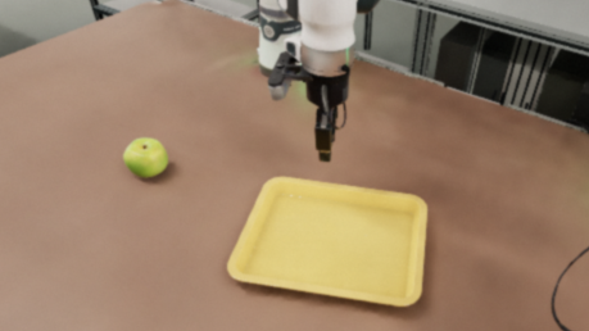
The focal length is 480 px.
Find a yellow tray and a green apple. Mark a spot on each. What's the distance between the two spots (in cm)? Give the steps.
Yellow tray: pixel (354, 241), depth ~ 90.5 cm
Green apple: pixel (145, 154), depth ~ 97.4 cm
Gap across the image ~ 46.2 cm
Depth gap = 97.4 - 90.5 = 6.9 cm
Distance = sqrt(gap across the image**2 + depth gap**2) = sqrt(46.2**2 + 6.9**2) = 46.7 cm
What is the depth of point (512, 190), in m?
1.05
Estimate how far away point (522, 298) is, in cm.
83.4
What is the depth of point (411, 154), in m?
1.12
